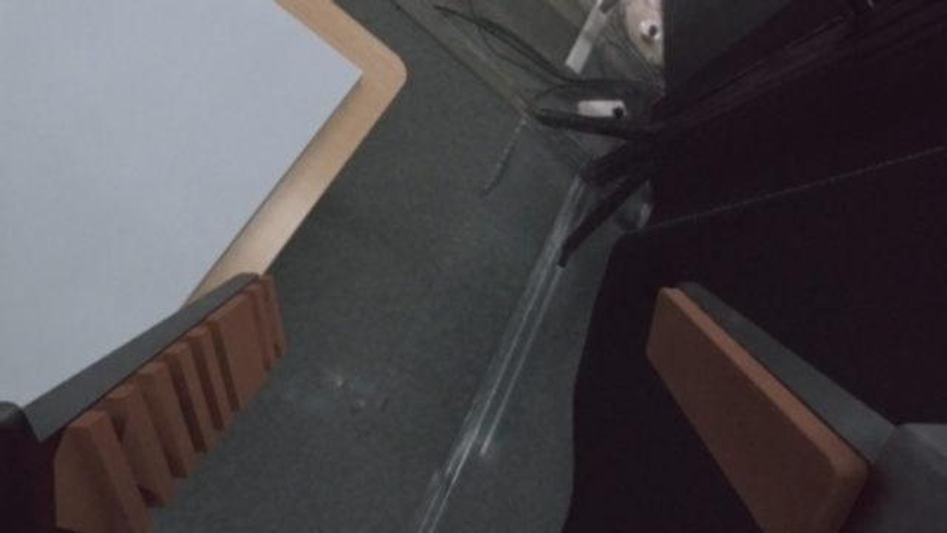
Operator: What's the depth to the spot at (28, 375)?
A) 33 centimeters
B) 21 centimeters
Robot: A
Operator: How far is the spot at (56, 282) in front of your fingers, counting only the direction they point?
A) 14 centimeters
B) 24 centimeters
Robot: B
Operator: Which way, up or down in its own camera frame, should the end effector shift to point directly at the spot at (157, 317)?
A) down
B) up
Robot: A
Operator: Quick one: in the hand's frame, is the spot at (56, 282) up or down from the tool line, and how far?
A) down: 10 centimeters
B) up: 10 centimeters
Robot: A
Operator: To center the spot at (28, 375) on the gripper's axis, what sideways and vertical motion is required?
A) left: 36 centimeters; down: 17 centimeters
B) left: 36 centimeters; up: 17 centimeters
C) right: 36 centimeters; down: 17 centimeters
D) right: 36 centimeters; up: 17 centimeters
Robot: A
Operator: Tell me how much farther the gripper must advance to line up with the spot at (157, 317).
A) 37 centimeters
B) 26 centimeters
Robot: B
